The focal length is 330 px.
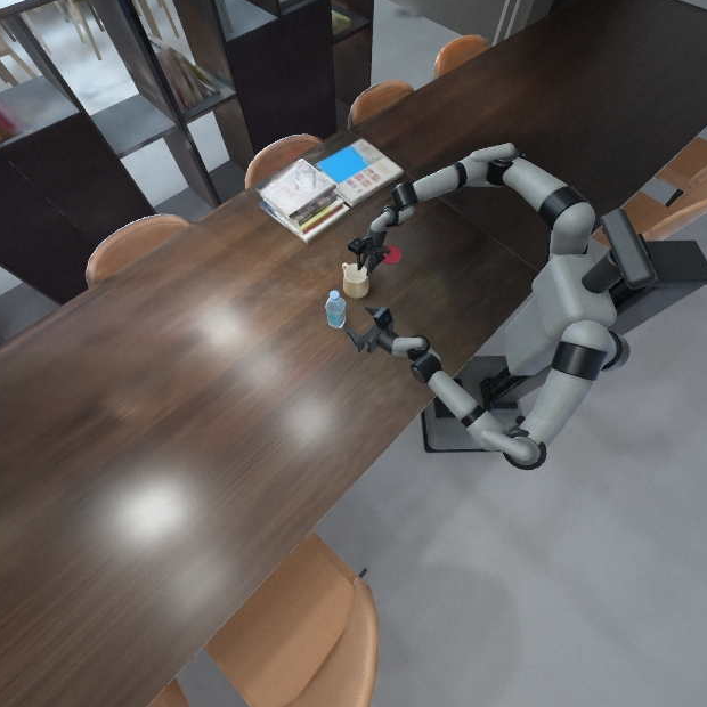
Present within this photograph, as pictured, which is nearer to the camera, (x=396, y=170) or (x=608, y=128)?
(x=396, y=170)

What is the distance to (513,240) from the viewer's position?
1.291 meters

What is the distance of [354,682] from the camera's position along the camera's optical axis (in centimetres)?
80.9

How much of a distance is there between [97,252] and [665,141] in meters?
2.479

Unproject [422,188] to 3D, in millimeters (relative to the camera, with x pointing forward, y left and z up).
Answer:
(894, -187, 445)

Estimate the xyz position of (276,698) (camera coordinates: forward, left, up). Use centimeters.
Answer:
(98.6, 22.7, -102.1)

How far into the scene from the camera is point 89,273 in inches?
48.07

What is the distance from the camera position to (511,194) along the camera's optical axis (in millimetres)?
1391

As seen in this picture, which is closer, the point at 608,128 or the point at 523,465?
the point at 523,465

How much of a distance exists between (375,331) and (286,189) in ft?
2.576

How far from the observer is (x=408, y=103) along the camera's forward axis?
164.9cm

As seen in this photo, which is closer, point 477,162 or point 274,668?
point 477,162

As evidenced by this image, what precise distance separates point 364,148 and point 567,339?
1237 mm

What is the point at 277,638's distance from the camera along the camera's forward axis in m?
1.043

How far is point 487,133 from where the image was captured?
155.1 cm

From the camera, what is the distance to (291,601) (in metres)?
1.081

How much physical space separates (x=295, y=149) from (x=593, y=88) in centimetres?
156.2

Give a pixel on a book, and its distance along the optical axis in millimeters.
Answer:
(306, 180), 1318 millimeters

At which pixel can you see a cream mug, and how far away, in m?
(356, 281), 1.208 m
